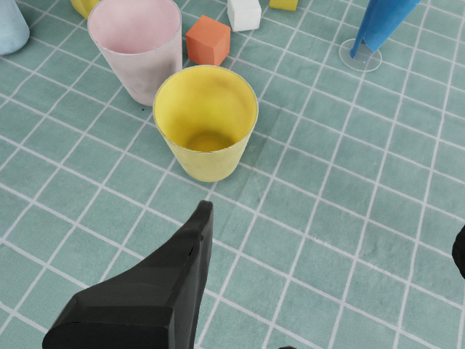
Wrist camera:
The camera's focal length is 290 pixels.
Question: What lateral offset do the fingertips have to make up to be aligned with the orange block at x=208, y=36? Measure in cm.
Answer: Left: 7.7 cm.

Question: What lateral offset do the fingertips have to make up to be aligned with the blue cone at x=383, y=12? Measure in cm.
Answer: Right: 9.1 cm.

Question: What lateral offset do the fingertips have to make up to be aligned with the spot at x=208, y=332? Measure in cm.
Answer: Left: 6.5 cm.

Question: What lateral offset do the fingertips have to make up to be aligned with the yellow cup at x=211, y=141? Measure in cm.
Answer: Left: 7.1 cm.

Question: What lateral offset do the fingertips have to make up to be aligned with the spot at x=85, y=206? Measure in cm.
Answer: Left: 18.3 cm.

